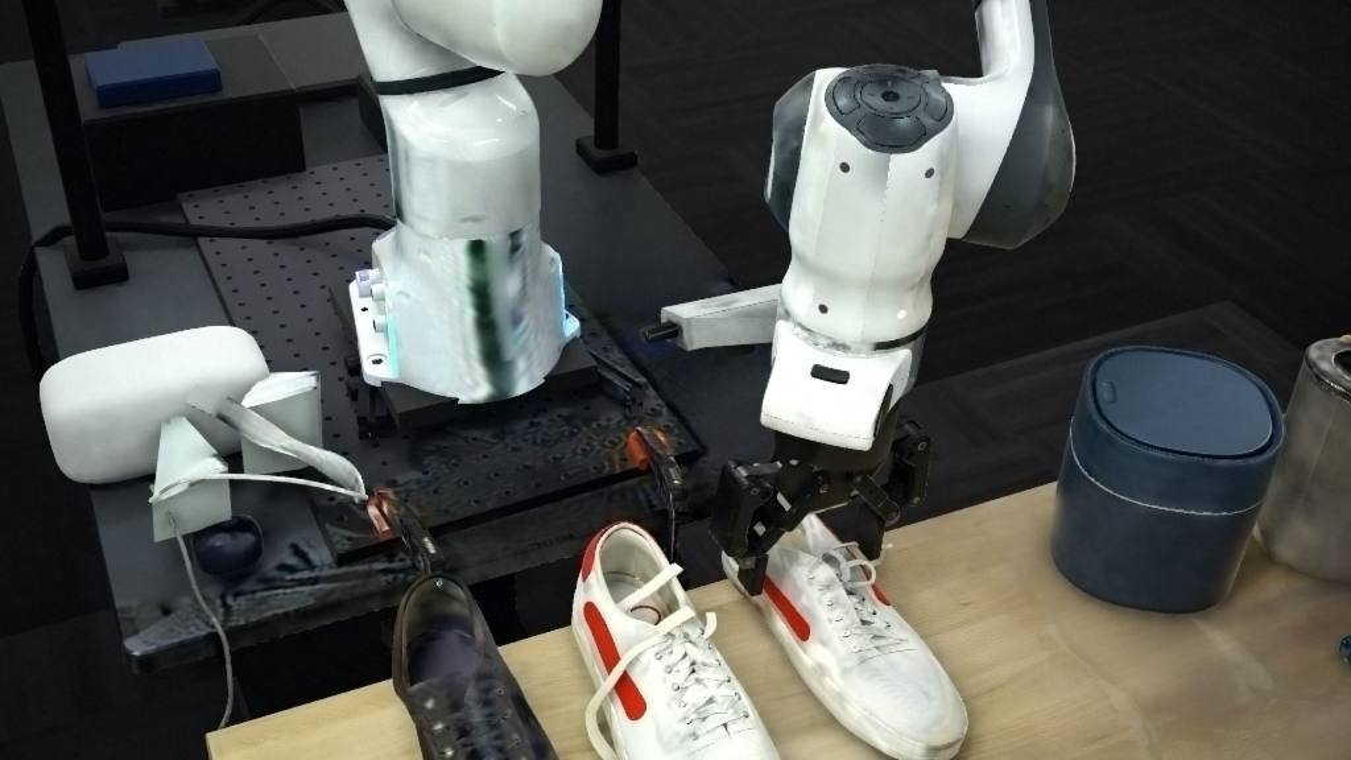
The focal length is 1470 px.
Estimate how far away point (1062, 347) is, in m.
2.868
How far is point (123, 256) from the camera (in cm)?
138.0
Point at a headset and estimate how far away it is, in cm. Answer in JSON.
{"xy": [153, 403], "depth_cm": 110.5}
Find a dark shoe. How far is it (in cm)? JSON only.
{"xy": [437, 682], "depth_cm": 86.3}
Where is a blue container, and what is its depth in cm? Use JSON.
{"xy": [1097, 544], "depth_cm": 102.2}
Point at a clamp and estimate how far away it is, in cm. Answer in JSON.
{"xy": [434, 560], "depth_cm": 102.7}
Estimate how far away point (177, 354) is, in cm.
113.7
